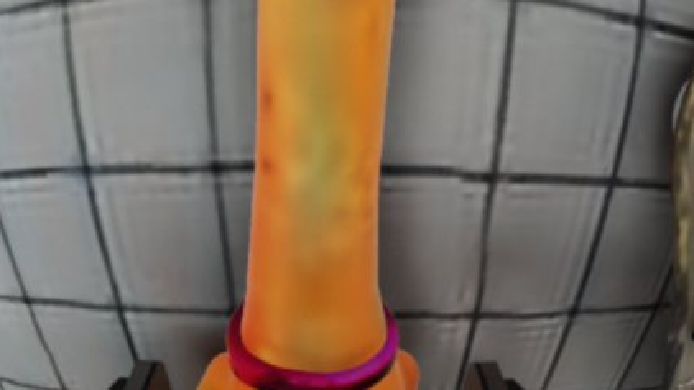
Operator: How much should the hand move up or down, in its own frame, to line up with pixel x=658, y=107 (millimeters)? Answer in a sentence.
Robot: In the gripper frame, the vertical correction needed to align with pixel x=658, y=107 is 78 mm up.
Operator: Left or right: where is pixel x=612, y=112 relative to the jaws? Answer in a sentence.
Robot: To reach pixel x=612, y=112, the hand has to go right.
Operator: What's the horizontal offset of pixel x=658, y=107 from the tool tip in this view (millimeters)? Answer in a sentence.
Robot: With respect to the gripper tips, the lateral displacement of pixel x=658, y=107 is 99 mm right.
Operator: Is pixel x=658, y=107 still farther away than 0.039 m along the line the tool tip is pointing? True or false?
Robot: False
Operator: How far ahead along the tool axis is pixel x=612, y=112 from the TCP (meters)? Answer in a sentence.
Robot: In the pointing direction, the distance still to close between the jaws and pixel x=612, y=112 is 0.016 m.
